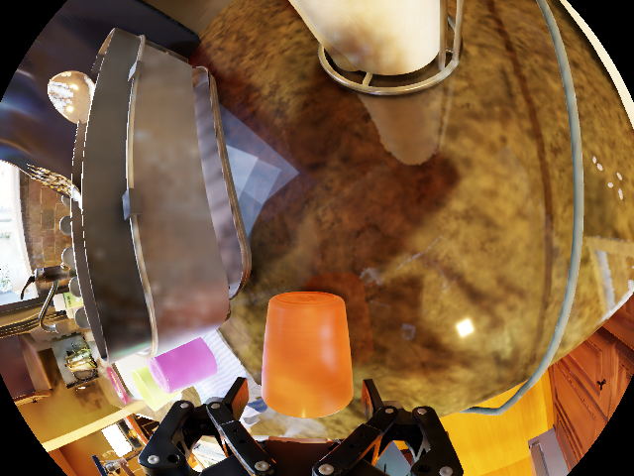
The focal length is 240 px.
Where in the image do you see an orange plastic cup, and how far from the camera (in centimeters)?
[309, 350], 14.1 centimeters

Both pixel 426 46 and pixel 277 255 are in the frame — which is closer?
pixel 426 46

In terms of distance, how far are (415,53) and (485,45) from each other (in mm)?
84

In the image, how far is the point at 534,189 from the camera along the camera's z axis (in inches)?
4.81

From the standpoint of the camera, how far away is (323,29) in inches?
4.74

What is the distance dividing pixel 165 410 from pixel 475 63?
0.832 meters

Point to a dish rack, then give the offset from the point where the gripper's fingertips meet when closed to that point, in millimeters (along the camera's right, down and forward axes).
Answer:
(175, 165), offset (-98, -169, -11)

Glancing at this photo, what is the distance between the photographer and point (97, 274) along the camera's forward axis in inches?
3.36

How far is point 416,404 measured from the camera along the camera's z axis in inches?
6.65

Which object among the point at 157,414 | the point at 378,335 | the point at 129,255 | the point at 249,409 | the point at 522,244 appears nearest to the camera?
the point at 129,255

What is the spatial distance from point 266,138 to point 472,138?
0.181 meters

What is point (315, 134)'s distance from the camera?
0.631 ft

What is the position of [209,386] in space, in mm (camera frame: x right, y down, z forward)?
(-164, 225, 287)

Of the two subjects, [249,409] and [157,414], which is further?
[157,414]

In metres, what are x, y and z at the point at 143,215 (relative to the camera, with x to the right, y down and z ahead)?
(-0.108, -0.014, 0.120)

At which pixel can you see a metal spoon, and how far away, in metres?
(78,113), 0.111 metres

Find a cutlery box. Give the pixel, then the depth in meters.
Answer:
(103, 206), 0.097 meters

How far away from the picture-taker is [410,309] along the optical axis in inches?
6.69

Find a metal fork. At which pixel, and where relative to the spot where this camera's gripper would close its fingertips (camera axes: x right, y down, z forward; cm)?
(69, 188), offset (-16.4, -14.8, -6.4)

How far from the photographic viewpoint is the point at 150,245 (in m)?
0.120

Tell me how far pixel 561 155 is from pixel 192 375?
43.4 centimetres

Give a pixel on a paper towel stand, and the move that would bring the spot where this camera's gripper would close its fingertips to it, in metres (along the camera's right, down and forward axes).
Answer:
(457, 25), offset (0.101, -0.253, -0.072)

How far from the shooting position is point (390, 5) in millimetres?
78
